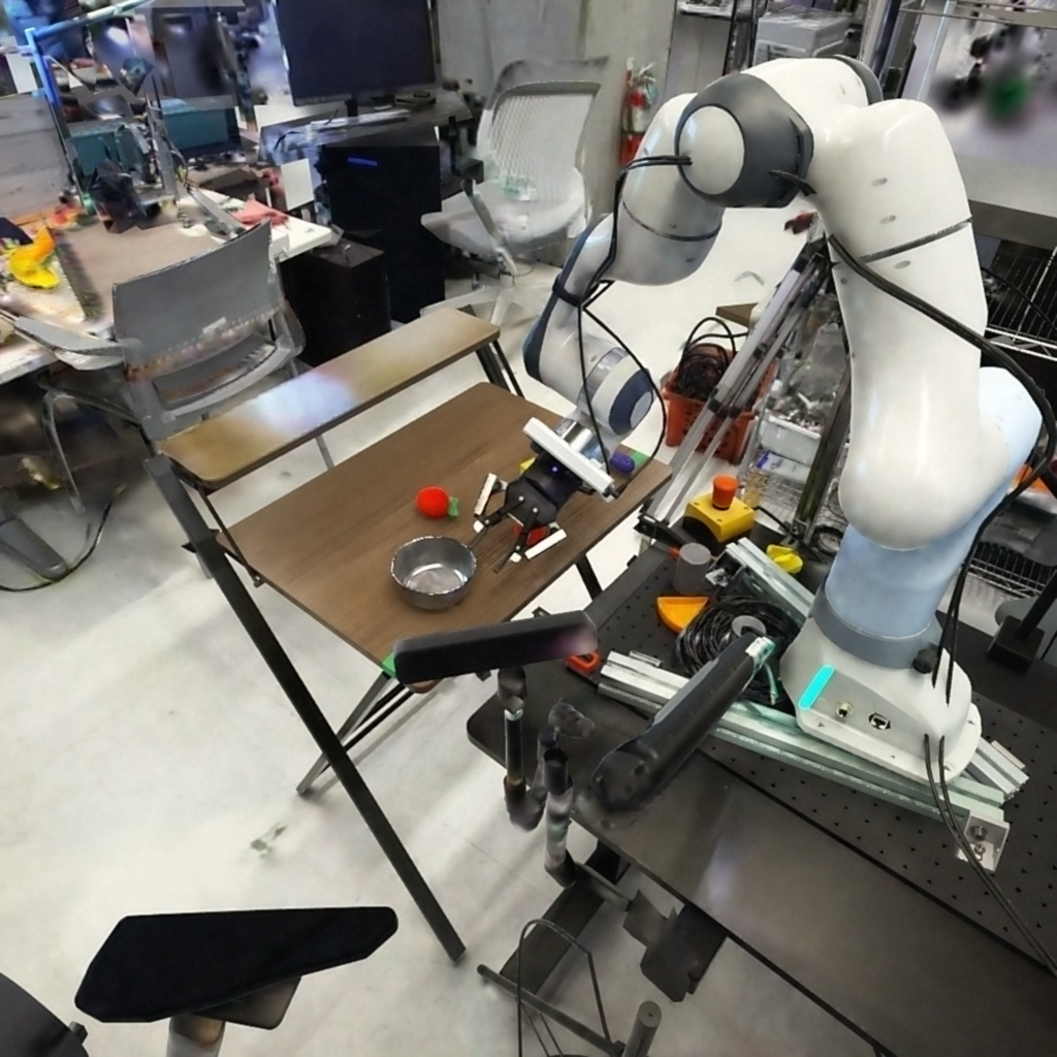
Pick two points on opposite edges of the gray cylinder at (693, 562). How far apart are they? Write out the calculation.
Actual size ≈ 7.6 cm
Edges: (685, 595), (698, 544)
Size in pixels = √((698 - 685)² + (595 - 544)²) = 53 px
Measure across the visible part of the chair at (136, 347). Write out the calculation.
Actual size ≈ 71.7 cm
Edges: (42, 408), (273, 260)
Size in pixels = √((273 - 42)² + (408 - 260)²) = 274 px
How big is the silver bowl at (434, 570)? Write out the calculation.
Actual size ≈ 11.4 cm
Edges: (392, 572), (474, 572)
Size in pixels = 474 - 392 = 82 px
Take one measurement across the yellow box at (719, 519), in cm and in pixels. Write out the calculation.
Actual size ≈ 9.0 cm
Edges: (697, 540), (740, 500)
Size in pixels = √((740 - 697)² + (540 - 500)²) = 59 px
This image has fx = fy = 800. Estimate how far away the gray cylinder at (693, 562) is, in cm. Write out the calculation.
Depth = focal length × actual size / size in pixels = 800 × 7.6 / 53 = 114.7 cm
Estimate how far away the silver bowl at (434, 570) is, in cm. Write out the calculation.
Depth = focal length × actual size / size in pixels = 800 × 11.4 / 82 = 111.2 cm
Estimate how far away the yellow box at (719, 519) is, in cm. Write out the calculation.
Depth = focal length × actual size / size in pixels = 800 × 9.0 / 59 = 122.0 cm
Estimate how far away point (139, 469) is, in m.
2.499
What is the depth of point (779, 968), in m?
0.779
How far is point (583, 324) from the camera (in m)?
1.047
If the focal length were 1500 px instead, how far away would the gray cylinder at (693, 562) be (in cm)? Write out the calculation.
Depth = focal length × actual size / size in pixels = 1500 × 7.6 / 53 = 215.1 cm
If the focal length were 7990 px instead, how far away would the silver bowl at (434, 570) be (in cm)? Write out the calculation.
Depth = focal length × actual size / size in pixels = 7990 × 11.4 / 82 = 1110.8 cm
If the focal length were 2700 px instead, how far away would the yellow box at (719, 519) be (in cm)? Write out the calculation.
Depth = focal length × actual size / size in pixels = 2700 × 9.0 / 59 = 411.9 cm
